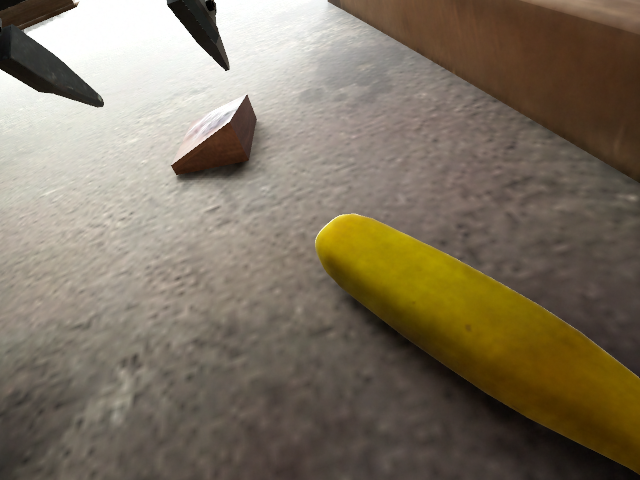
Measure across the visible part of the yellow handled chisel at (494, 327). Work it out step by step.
Actual size ≈ 3.5 cm
Endpoints: (464, 378), (516, 292)
Size in pixels = √((516 − 464)² + (378 − 292)²) = 100 px
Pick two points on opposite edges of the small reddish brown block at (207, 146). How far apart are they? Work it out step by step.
Actual size ≈ 7.7 cm
Endpoints: (171, 165), (255, 123)
Size in pixels = √((255 − 171)² + (165 − 123)²) = 94 px
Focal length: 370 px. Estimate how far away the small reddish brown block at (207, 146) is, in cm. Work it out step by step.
Distance from the camera = focal length × actual size / size in pixels = 370 × 7.7 / 94 = 30.3 cm
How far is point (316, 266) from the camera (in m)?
0.196
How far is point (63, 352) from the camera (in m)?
0.203
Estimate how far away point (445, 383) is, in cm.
14.1
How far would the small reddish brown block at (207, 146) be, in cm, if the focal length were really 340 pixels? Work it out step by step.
Distance from the camera = focal length × actual size / size in pixels = 340 × 7.7 / 94 = 27.9 cm
